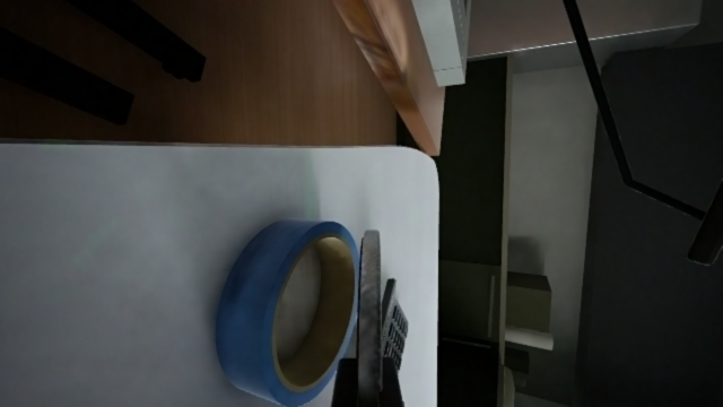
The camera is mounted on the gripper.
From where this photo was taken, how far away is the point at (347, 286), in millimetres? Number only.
206
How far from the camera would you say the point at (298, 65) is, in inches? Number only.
53.8
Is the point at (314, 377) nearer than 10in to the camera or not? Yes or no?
yes
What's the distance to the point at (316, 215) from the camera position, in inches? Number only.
8.2
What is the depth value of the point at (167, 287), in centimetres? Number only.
11.7
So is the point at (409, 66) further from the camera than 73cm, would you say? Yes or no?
no
